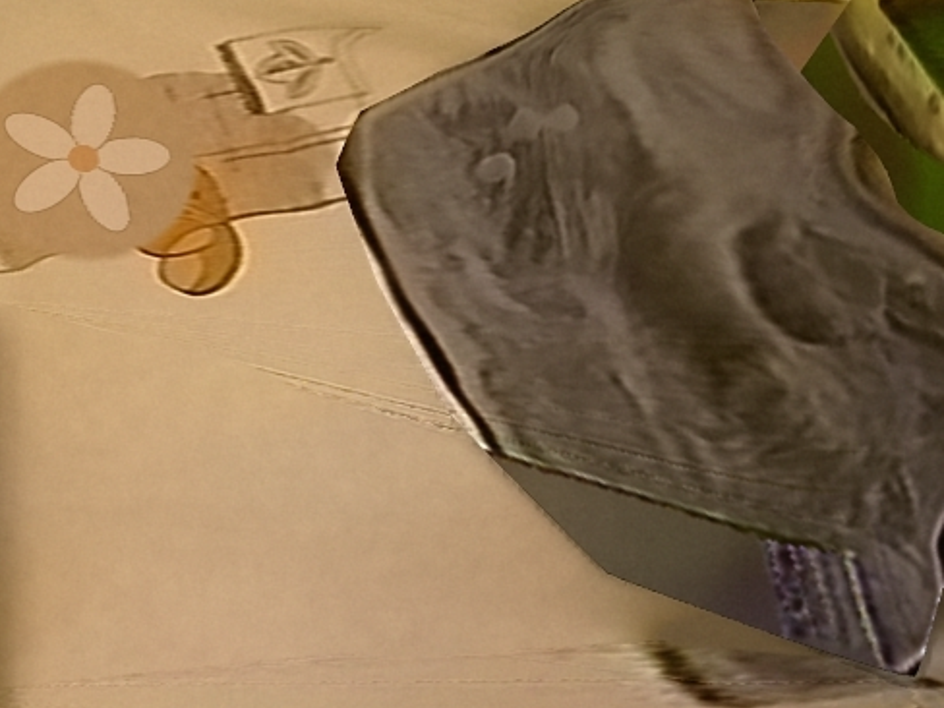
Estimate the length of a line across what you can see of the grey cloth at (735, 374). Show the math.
Actual size ≈ 51.9 cm
Edges: (487, 51), (930, 629)
Apparent size = √((930 − 487)² + (629 − 51)²) = 728 px
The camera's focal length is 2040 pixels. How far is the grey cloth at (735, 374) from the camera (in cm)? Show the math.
Depth = focal length × actual size / apparent size = 2040 × 51.9 / 728 = 145.4 cm
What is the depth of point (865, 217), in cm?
140.7
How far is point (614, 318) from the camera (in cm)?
143.8
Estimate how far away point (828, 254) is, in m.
1.436
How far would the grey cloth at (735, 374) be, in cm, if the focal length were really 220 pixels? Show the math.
Depth = focal length × actual size / apparent size = 220 × 51.9 / 728 = 15.7 cm
